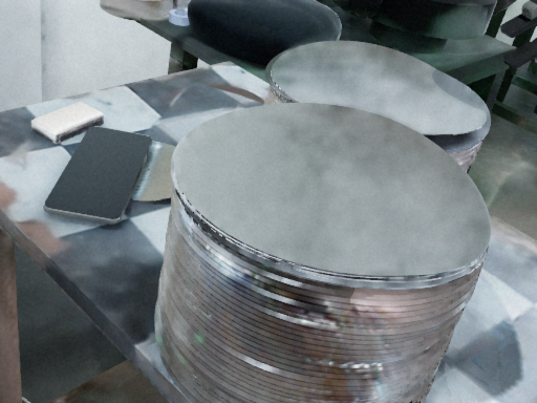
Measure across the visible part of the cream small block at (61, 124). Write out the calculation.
Physical size ~ 7.7 cm
Opposite edges: (37, 134), (98, 111)
Size in the image = sqrt((98 - 37)**2 + (134 - 111)**2) = 65 px
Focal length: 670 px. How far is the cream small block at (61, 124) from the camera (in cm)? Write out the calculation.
Distance from the camera = focal length * physical size / size in the image = 670 * 7.7 / 65 = 79.4 cm
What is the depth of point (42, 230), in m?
0.617
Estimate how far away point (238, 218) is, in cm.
42.1
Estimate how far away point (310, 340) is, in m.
0.418
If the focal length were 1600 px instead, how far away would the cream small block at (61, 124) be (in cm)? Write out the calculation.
Distance from the camera = focal length * physical size / size in the image = 1600 * 7.7 / 65 = 189.5 cm
